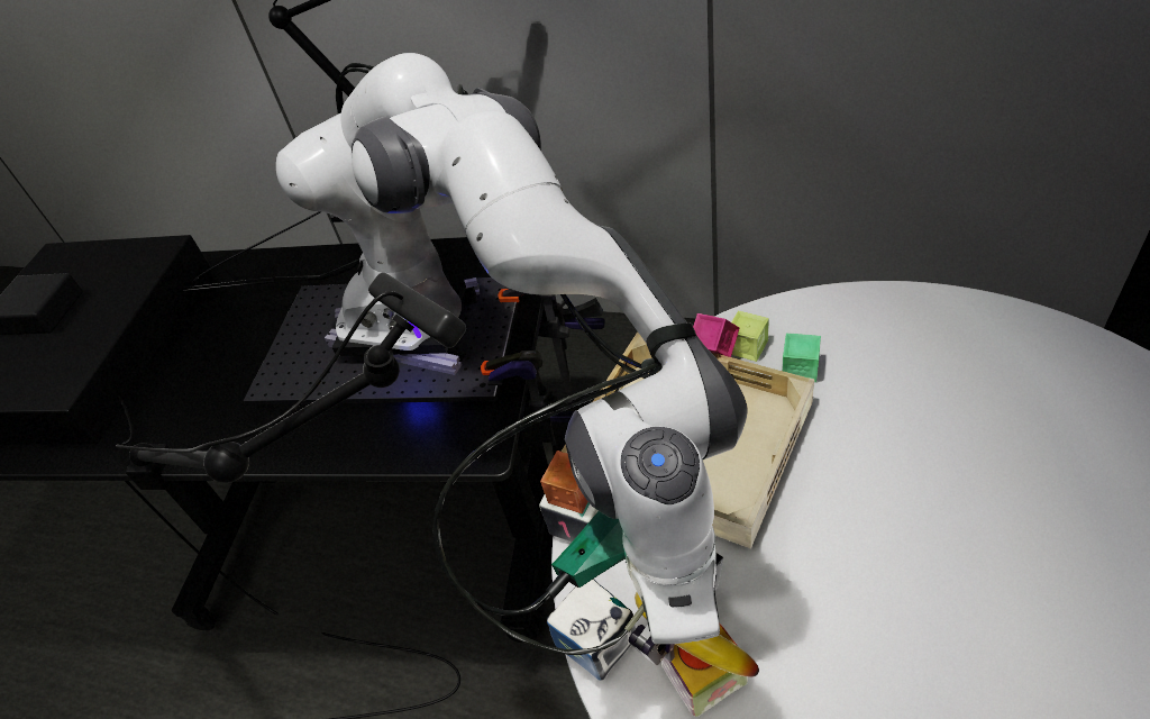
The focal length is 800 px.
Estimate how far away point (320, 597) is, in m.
1.98
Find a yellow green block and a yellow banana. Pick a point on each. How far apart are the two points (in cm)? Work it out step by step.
Yellow green block: at (749, 330), depth ≈ 130.2 cm
Yellow banana: at (708, 653), depth ≈ 89.0 cm
Difference in the image plane ≈ 39.9 cm
Depth difference = 130.2 - 89.0 = 41.2 cm
Distance = sqrt(difference in the image plane^2 + depth difference^2) = sqrt(39.9^2 + 41.2^2) = 57.4 cm
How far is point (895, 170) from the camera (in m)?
1.91
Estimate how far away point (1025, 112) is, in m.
1.74
